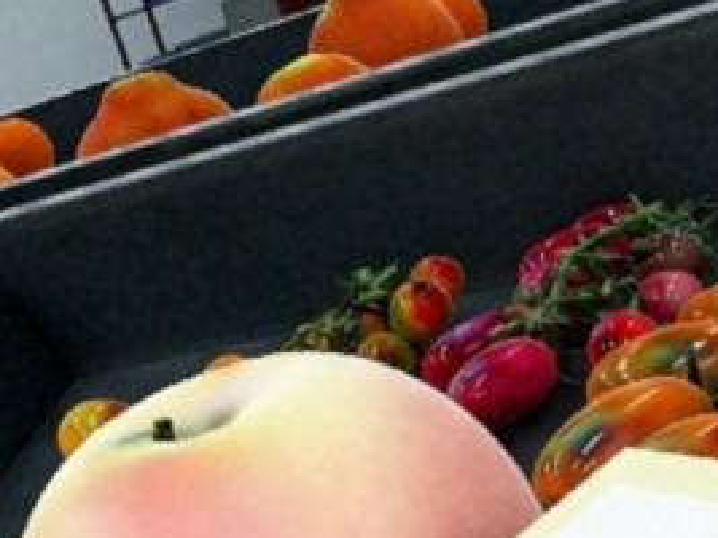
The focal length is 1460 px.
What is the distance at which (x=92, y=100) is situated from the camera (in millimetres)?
1465

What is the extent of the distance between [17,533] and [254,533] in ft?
0.828

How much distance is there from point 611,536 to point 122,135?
0.570 metres

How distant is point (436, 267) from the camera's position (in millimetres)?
456

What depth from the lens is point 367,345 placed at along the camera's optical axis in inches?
17.07

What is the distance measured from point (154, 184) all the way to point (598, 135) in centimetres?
16.1

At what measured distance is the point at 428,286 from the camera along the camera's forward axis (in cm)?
43.3

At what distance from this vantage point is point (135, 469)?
0.196 metres

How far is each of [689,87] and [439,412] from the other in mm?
291

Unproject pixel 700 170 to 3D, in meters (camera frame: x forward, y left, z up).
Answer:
(0.480, -0.106, 0.030)

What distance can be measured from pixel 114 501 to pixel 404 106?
32.5 centimetres

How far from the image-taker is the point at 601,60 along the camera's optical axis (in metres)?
0.479

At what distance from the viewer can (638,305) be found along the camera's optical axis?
40.0 centimetres

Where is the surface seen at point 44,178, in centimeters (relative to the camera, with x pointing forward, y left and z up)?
(68.1, 14.8, 4.3)

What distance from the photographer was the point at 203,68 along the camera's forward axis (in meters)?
1.418

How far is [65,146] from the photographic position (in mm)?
1491

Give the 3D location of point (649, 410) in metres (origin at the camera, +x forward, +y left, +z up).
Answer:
(0.301, -0.057, -0.028)

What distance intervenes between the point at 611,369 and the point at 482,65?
11.16 inches
